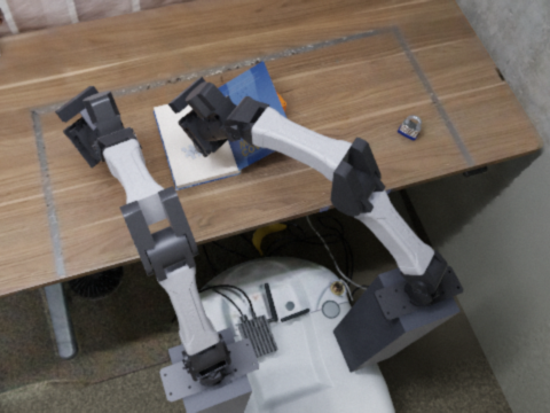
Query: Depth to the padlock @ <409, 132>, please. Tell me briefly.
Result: 4.6 ft, roughly.
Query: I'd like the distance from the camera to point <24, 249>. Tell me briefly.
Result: Maybe 4.0 ft.
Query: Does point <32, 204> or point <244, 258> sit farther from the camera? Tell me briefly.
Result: It would be point <244, 258>.
